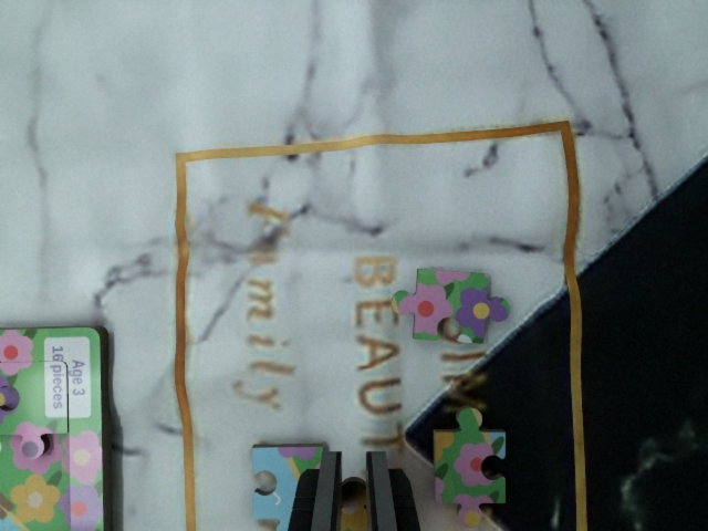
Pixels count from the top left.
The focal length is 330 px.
For this image, determine the depth of the spot at column 548, row 117. In cm, please.
=> 14.5 cm
From this vantage point, how far off is the spot at column 212, row 514? In cm, please.
=> 14.4 cm
At what distance from the camera does the spot at column 35, row 66 appear? In cm, please.
=> 14.5 cm
Would the spot at column 643, row 354 be more than 30 cm from the camera in this shot? (Y/N)
=> N
what is distance between the spot at column 35, row 66 and the spot at column 592, row 305
In cm, please.
=> 26.2 cm
Tell me the distance from the viewpoint to the spot at column 469, row 28. In cm, please.
=> 14.6 cm
What's the depth of the spot at column 607, row 437 in this frame? In cm, please.
=> 14.4 cm
